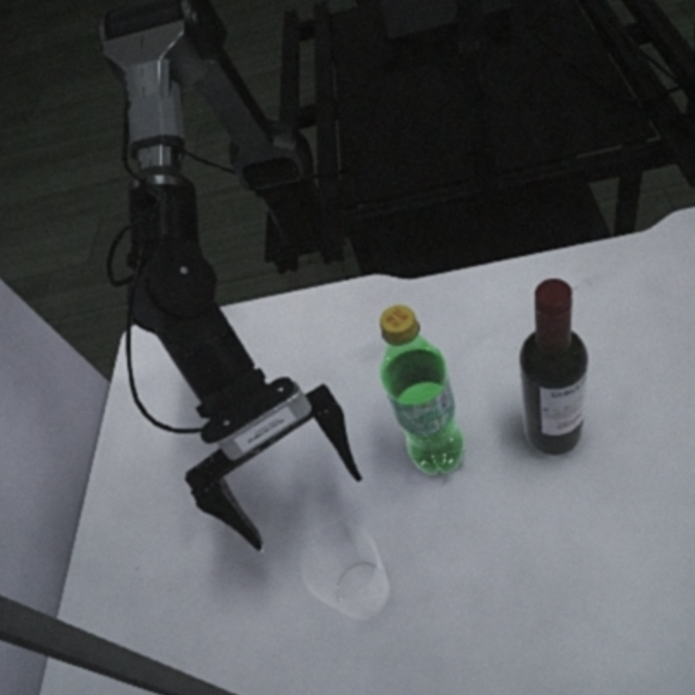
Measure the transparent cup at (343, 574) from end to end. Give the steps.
True size ≈ 7.2 cm
Edges: (329, 605), (366, 529)
Size in the image = √((366 - 329)² + (605 - 529)²) = 85 px
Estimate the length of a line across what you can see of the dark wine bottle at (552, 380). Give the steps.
True size ≈ 5.7 cm
Edges: (521, 380), (586, 380)
Size in the image = 586 - 521 = 65 px
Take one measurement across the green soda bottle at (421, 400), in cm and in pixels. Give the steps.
True size ≈ 5.8 cm
Edges: (392, 409), (452, 392)
Size in the image = √((452 - 392)² + (409 - 392)²) = 62 px
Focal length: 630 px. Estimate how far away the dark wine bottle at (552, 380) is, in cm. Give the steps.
Distance = focal length · true size / size in the image = 630 · 5.7 / 65 = 55.2 cm
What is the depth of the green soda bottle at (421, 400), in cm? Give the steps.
Distance = focal length · true size / size in the image = 630 · 5.8 / 62 = 58.9 cm
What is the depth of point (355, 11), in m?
1.420
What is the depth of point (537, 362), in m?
0.555
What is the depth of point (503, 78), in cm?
113.2
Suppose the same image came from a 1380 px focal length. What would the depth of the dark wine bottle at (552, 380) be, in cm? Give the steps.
Distance = focal length · true size / size in the image = 1380 · 5.7 / 65 = 121.0 cm
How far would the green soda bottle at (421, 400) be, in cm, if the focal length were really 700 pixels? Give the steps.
Distance = focal length · true size / size in the image = 700 · 5.8 / 62 = 65.5 cm
